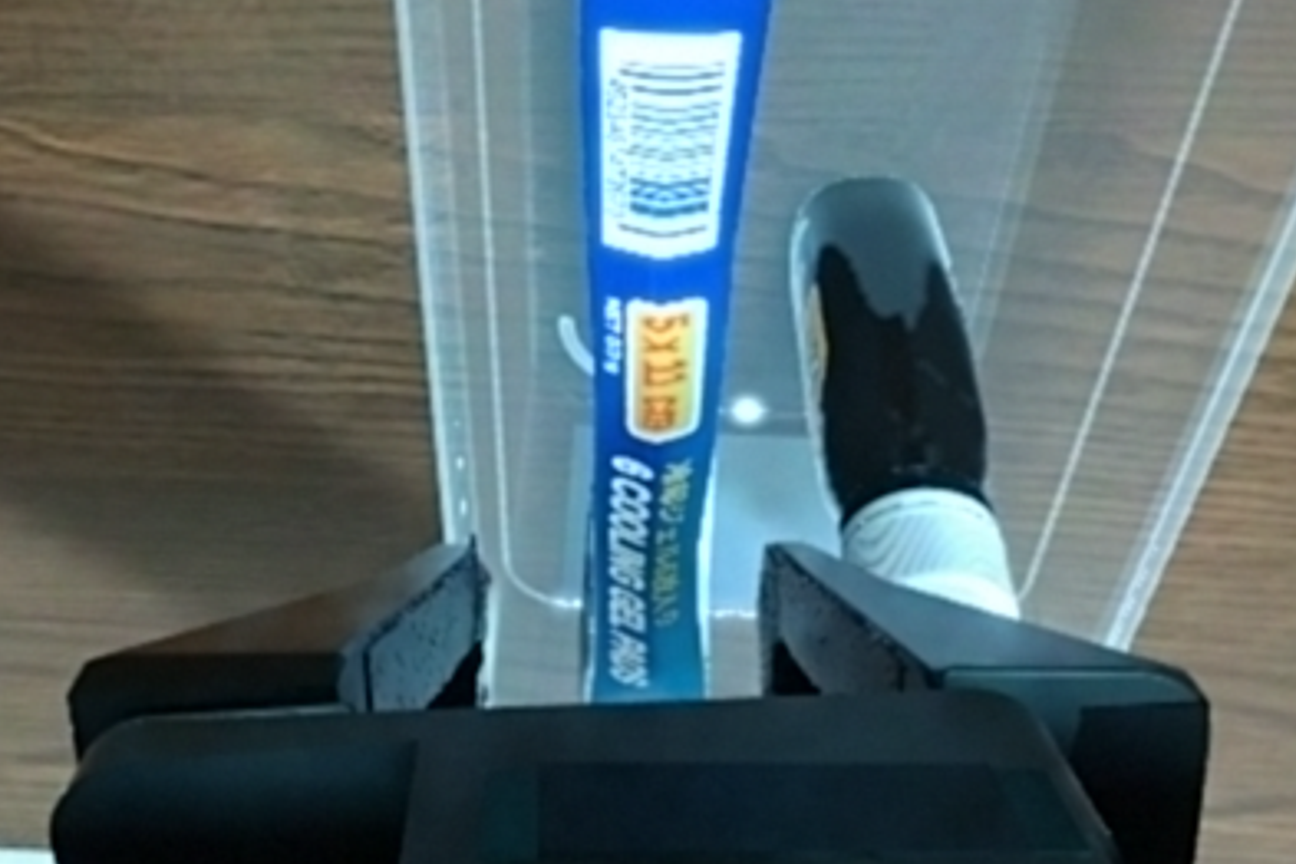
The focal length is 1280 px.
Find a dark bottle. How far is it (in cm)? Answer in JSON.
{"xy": [875, 377], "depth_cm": 24.6}
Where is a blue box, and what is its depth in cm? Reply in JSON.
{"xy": [654, 179], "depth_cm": 17.7}
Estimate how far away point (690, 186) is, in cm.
17.9
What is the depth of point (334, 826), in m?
0.09
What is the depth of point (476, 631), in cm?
15.5
